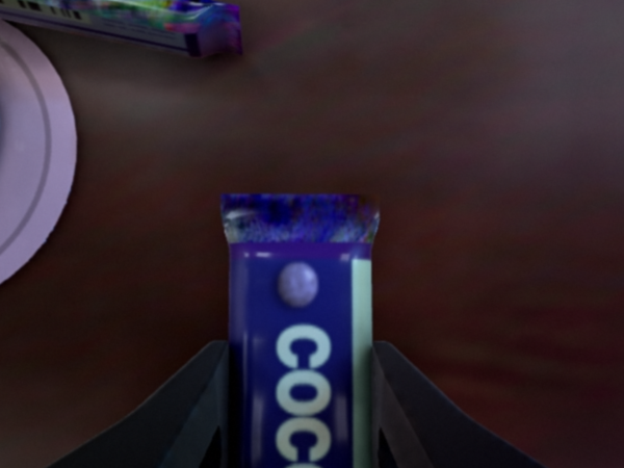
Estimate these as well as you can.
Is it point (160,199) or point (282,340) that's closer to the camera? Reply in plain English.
Of point (160,199) and point (282,340), the lower depth value goes to point (282,340).

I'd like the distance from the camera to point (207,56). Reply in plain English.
Measured from the camera, point (207,56) is 16.5cm away.

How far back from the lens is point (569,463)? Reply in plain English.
Measured from the camera, point (569,463) is 15.3cm away.

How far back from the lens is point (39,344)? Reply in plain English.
Point (39,344) has a depth from the camera of 15.5cm.

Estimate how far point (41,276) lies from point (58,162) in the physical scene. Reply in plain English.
The distance separating point (58,162) and point (41,276) is roughly 2.8cm.

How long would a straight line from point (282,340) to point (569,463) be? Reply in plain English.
Point (282,340) and point (569,463) are 8.6cm apart.

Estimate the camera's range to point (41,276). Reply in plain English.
The image puts point (41,276) at a depth of 15.7cm.

